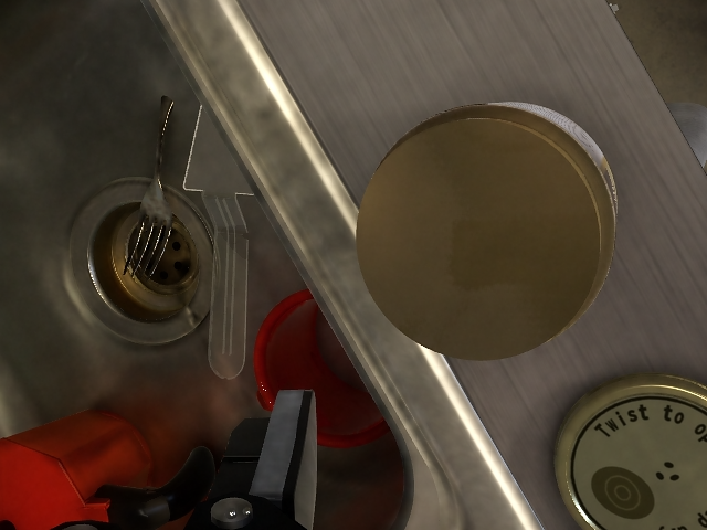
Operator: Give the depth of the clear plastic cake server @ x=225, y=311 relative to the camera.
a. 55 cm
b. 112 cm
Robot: a. 55 cm
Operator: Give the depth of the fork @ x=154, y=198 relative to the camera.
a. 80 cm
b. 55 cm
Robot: b. 55 cm
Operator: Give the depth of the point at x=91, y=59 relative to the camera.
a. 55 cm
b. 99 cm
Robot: a. 55 cm
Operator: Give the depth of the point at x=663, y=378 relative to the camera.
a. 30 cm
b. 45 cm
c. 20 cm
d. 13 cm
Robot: a. 30 cm
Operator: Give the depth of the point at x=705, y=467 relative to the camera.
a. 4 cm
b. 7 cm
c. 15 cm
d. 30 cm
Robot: d. 30 cm
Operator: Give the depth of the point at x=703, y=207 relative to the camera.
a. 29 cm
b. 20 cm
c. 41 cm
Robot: a. 29 cm
